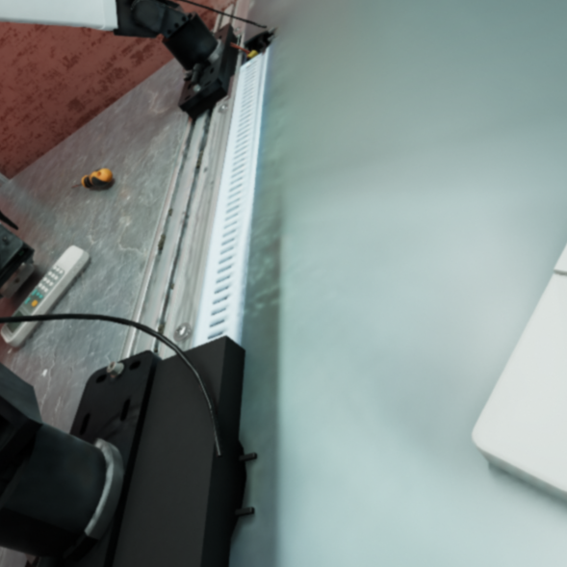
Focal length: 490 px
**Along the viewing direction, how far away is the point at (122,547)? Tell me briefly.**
26.5 cm, roughly.

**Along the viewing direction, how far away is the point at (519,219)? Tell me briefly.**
26.7 cm, roughly.

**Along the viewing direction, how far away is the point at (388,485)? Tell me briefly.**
22.6 cm, roughly.

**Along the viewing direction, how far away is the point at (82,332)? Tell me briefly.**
48.9 cm, roughly.

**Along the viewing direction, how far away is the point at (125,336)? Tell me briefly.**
43.8 cm, roughly.

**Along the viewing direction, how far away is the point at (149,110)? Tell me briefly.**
82.3 cm, roughly.

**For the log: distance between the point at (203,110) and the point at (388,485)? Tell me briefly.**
Best guess: 56.7 cm.

